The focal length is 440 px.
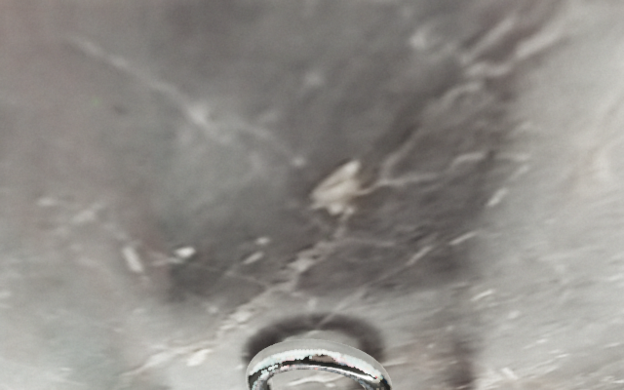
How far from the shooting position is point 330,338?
3.05 inches

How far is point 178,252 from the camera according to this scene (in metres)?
0.062

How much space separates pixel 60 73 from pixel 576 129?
2.15 inches

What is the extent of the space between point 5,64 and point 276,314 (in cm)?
4.9

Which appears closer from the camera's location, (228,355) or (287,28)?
(287,28)

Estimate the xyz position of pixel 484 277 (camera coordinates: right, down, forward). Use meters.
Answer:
(0.026, 0.012, 0.067)

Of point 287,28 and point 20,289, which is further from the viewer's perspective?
point 20,289

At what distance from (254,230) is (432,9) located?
34 millimetres

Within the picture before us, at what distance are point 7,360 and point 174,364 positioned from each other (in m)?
0.029

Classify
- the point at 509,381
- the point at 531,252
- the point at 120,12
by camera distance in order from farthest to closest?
1. the point at 509,381
2. the point at 531,252
3. the point at 120,12

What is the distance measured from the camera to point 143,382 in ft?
0.284

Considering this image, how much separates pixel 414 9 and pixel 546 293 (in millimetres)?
52

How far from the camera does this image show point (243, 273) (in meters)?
0.065

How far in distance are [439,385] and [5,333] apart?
0.263ft

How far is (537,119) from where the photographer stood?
4.9cm

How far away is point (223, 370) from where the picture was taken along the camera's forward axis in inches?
3.31

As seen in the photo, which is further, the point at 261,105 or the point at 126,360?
the point at 126,360

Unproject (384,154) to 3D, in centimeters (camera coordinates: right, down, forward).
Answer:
(0.8, -0.5, 5.1)

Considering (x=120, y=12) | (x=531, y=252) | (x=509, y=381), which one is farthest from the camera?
(x=509, y=381)

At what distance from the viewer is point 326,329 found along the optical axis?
0.075m

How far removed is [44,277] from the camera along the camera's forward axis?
2.54 inches

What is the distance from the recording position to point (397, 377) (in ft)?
0.288

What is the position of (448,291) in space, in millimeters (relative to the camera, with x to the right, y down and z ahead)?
(21, 15, 69)
